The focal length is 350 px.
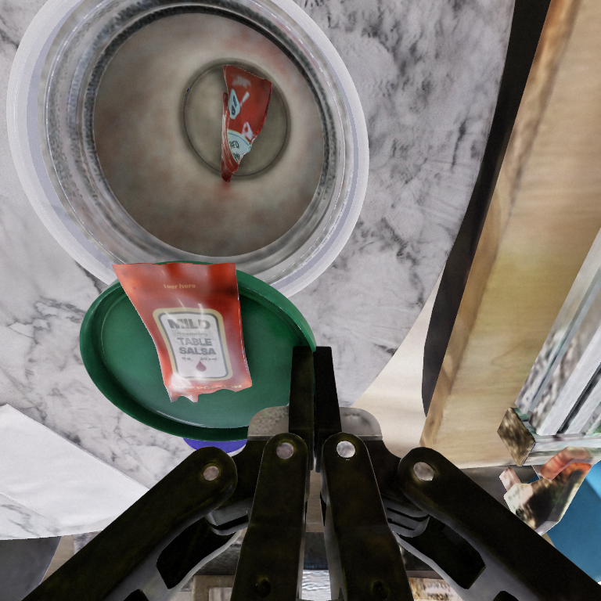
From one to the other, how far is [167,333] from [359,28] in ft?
0.699

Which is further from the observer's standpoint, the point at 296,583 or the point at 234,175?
the point at 234,175

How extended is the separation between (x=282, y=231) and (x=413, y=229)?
0.164 m

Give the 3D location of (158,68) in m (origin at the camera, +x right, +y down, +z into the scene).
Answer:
(-0.062, -0.101, 0.153)

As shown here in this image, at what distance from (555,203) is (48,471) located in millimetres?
572

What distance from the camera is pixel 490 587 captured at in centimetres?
7.6

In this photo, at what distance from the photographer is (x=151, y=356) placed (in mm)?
132

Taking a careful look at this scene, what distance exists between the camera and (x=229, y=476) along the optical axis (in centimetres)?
8.5

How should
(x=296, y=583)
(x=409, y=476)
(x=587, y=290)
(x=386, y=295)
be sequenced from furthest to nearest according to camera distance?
(x=386, y=295) > (x=587, y=290) > (x=409, y=476) > (x=296, y=583)

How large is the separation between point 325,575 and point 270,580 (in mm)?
1763

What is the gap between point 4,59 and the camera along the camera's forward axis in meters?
0.208

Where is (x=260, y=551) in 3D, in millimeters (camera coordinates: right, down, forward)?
(-8, 48, 68)

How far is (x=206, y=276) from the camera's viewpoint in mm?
103

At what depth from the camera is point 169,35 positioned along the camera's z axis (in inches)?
5.03

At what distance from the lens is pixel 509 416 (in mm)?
334

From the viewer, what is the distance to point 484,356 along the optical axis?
29.5cm

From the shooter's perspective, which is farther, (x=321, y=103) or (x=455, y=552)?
(x=321, y=103)
